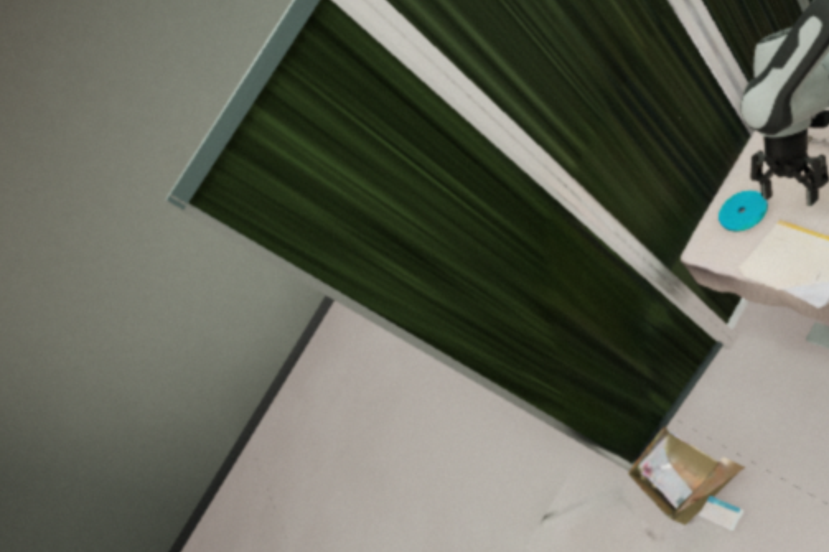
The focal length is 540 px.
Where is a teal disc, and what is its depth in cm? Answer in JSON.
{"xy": [752, 218], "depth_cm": 134.0}
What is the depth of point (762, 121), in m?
0.901
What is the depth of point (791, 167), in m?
1.059
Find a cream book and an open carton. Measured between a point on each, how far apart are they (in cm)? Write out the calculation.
Cream book: at (805, 254), depth ≈ 121.5 cm
Open carton: at (694, 460), depth ≈ 191.0 cm
Offset across the image ≈ 66.6 cm
Depth offset = 191.0 - 121.5 = 69.5 cm
Total distance = √(offset across the image² + depth offset²) = √(66.6² + 69.5²) = 96.3 cm
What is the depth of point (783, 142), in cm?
102.6
